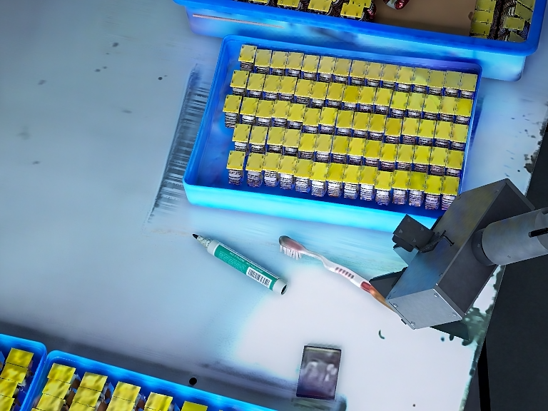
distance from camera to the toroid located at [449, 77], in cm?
197
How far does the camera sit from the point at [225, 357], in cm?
181
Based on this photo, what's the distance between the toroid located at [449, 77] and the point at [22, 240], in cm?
52
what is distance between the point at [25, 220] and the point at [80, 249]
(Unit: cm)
8
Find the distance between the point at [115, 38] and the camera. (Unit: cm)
208
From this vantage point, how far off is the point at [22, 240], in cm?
191
